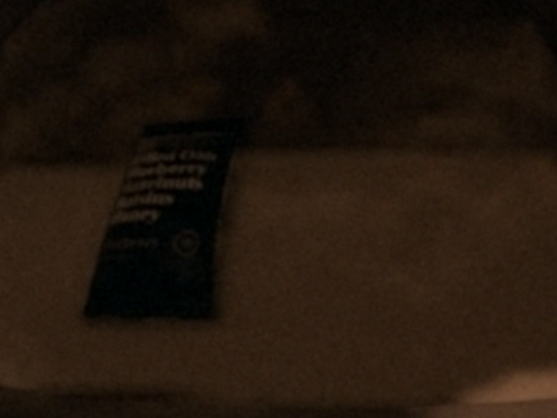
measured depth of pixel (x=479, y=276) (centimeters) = 20.0
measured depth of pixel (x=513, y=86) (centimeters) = 28.5
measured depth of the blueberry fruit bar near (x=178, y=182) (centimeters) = 23.5
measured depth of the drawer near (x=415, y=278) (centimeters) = 20.3
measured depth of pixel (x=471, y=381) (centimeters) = 17.0
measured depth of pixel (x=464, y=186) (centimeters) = 23.4
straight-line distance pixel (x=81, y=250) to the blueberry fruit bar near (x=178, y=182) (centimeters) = 6.3
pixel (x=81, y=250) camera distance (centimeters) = 23.5
